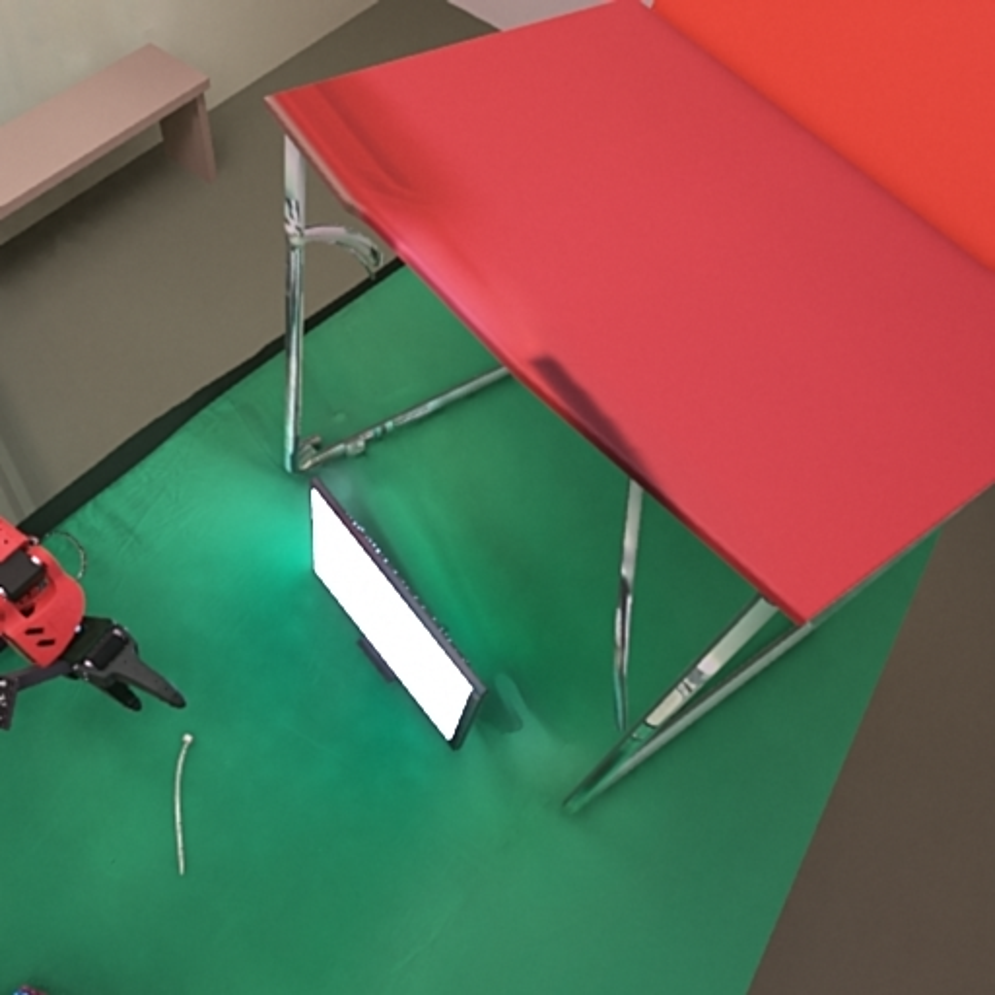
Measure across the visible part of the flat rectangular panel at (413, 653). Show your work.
Physical size ≈ 24.9 cm
Opposite edges: (311, 527), (472, 727)
Size in pixels = √((472 - 311)² + (727 - 527)²) = 257 px
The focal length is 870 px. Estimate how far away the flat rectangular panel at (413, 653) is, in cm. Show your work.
Depth = focal length × physical size / size in pixels = 870 × 24.9 / 257 = 84.3 cm
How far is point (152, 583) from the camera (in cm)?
90.0
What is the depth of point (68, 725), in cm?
81.8
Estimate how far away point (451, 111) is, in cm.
63.8
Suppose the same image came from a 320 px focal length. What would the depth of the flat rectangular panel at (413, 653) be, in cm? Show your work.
Depth = focal length × physical size / size in pixels = 320 × 24.9 / 257 = 31.0 cm
